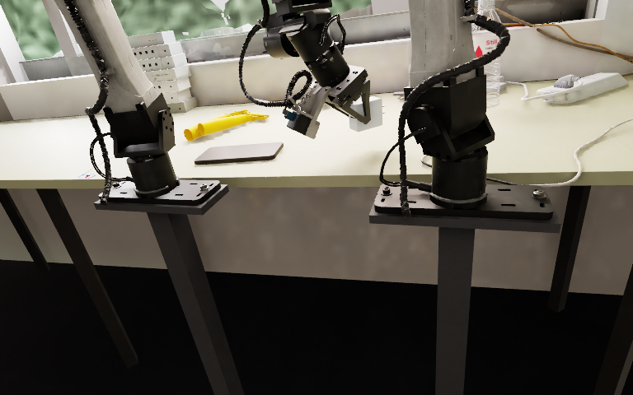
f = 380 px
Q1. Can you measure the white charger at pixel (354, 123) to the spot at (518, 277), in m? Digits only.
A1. 1.01

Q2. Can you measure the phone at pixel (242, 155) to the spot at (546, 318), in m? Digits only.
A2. 1.12

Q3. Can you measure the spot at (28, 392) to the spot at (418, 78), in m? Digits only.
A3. 1.53

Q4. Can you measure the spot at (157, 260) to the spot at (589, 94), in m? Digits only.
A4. 1.70

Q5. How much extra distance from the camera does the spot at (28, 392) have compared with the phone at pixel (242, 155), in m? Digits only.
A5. 0.48

